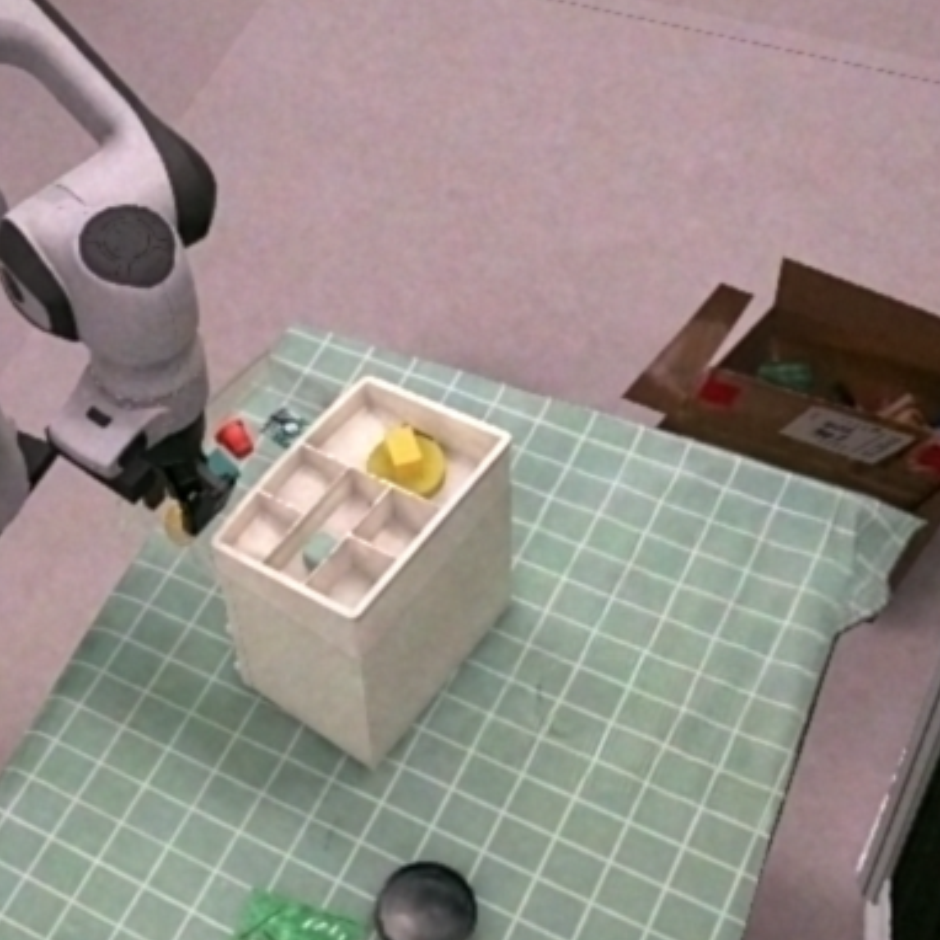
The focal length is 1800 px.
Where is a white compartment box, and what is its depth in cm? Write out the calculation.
Location: (441, 567)
Edge pixels: (234, 648), (433, 403)
Size in the image = √((433 − 234)² + (648 − 403)²) = 316 px
Real size ≈ 27.6 cm
Depth = focal length × real size ÷ size in the image = 1800 × 27.6 ÷ 316 = 157.2 cm
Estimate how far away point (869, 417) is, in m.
2.241
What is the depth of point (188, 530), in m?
1.514
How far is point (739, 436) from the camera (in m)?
2.287
